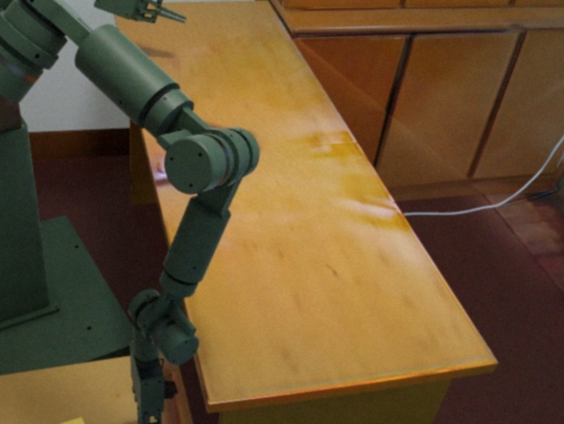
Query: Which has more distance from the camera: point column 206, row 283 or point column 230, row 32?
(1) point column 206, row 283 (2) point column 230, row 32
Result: 2
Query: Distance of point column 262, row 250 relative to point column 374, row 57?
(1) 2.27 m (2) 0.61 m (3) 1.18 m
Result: 3
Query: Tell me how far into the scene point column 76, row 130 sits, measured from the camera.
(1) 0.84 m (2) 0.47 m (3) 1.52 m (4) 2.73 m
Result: 4
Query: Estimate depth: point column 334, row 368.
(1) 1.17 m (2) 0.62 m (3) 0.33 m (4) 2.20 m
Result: 1
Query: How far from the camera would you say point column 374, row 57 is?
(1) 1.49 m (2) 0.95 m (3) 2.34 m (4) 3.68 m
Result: 3
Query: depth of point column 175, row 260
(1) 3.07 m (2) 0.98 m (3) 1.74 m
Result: 2
